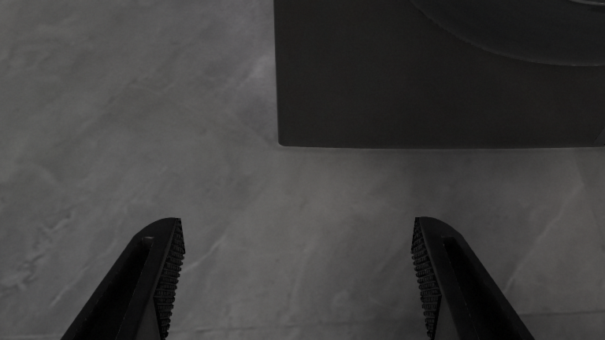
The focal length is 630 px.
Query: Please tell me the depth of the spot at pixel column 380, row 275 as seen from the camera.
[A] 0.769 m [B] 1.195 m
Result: A
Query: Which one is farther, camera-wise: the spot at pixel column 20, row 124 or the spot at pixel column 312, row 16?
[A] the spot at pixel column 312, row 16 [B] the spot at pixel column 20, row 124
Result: B
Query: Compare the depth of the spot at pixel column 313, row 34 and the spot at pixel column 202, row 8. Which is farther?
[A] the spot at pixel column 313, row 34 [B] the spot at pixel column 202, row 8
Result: B
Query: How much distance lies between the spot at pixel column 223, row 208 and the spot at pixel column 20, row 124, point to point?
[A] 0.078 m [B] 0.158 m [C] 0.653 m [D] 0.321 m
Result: D
